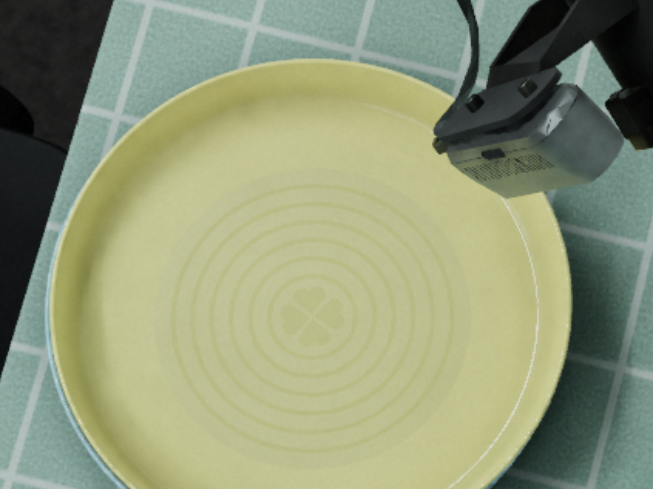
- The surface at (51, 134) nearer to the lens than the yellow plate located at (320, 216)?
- No
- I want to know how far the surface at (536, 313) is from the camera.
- Approximately 1.46 m
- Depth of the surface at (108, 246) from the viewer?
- Approximately 1.47 m
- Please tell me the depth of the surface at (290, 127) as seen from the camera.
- Approximately 1.49 m
